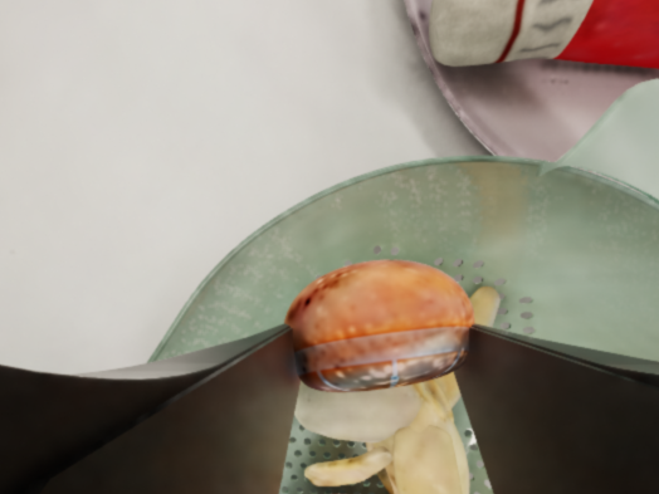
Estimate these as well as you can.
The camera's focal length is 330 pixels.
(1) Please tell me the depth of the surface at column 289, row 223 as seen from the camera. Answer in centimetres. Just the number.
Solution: 8.8
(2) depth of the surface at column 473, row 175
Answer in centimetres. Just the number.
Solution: 8.6
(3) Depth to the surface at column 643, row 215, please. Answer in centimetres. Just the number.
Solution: 7.8
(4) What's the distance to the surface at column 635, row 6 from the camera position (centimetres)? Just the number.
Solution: 12.5
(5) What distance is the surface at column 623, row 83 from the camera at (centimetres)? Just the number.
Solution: 16.9
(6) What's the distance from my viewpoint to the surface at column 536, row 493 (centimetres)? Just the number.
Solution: 5.5
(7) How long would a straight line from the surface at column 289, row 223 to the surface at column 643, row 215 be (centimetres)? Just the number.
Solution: 8.9
